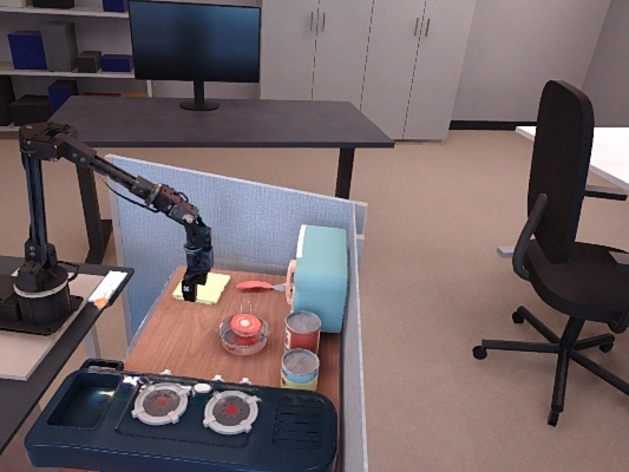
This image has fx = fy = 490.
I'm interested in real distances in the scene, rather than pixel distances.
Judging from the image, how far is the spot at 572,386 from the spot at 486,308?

52 cm

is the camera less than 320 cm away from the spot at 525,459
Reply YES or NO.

YES

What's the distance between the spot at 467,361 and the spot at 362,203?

120 cm

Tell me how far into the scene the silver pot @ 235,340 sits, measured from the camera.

96 cm

